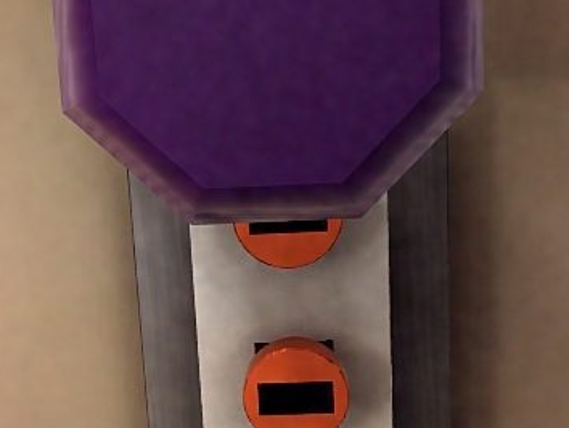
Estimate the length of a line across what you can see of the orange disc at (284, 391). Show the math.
True size: about 1.7 cm
Edge pixels: (242, 391), (348, 391)
Size in the image = 348 - 242 = 106 px
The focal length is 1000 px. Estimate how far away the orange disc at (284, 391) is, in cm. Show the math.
Distance from the camera = focal length * true size / size in the image = 1000 * 1.7 / 106 = 16.0 cm
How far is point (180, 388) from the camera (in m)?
0.185
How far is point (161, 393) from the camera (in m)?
0.185
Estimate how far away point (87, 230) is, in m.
0.187
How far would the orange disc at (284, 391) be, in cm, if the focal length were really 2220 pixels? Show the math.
Distance from the camera = focal length * true size / size in the image = 2220 * 1.7 / 106 = 35.6 cm
